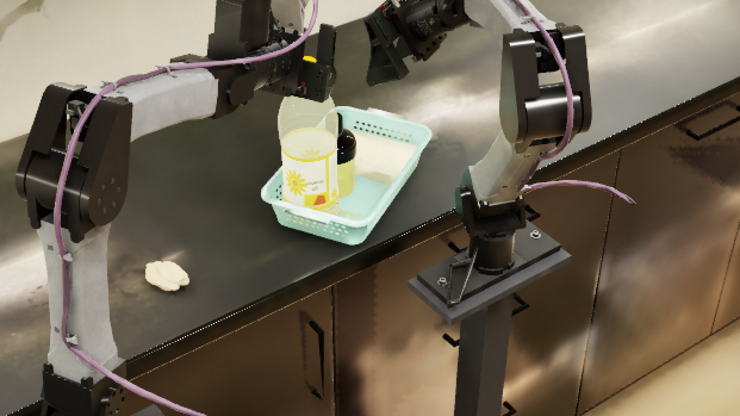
Report the depth value at the mint-green plastic basket seen at x=359, y=211.
A: 374 centimeters
B: 78 centimeters
C: 170 centimeters
D: 822 centimeters
C
Report the depth difference of the point at x=167, y=237 with respect to the point at x=31, y=380.
A: 23 centimeters
B: 41 centimeters
A
How far does the camera sit from the point at x=605, y=14?
A: 419 centimeters
B: 221 centimeters
B
how far away is the mint-green plastic basket seen at x=359, y=211 from the point at x=605, y=14
A: 149 centimeters
B: 527 centimeters
C: 80 centimeters
D: 281 centimeters
C
